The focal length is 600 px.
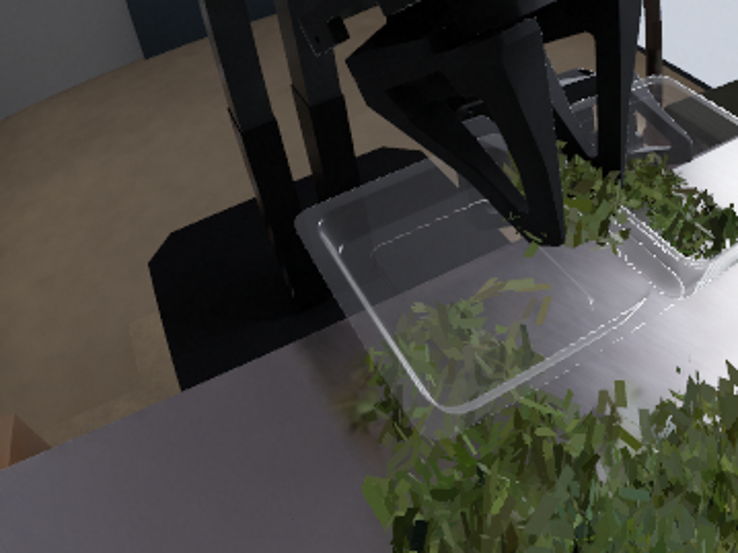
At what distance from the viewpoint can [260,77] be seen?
0.699 m

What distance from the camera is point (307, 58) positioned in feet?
2.323

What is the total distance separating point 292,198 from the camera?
83.5 centimetres

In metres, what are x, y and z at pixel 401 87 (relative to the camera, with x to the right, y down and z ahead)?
(0.010, -0.059, 0.183)

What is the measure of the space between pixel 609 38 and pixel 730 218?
0.132 m

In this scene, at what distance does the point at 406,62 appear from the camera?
0.538ft

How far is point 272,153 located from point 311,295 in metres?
0.276

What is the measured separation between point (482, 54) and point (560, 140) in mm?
86

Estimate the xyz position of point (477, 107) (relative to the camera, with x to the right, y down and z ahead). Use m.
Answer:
(0.065, -0.101, 0.349)

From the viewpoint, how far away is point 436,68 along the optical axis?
6.07 inches

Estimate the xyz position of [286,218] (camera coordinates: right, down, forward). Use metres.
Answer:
(-0.118, -0.081, 0.853)

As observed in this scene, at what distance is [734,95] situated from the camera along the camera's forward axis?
1001 millimetres

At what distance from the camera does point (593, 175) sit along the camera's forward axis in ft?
0.677

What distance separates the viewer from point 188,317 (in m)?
1.019

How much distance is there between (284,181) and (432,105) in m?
0.640

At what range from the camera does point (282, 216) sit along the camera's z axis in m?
0.848
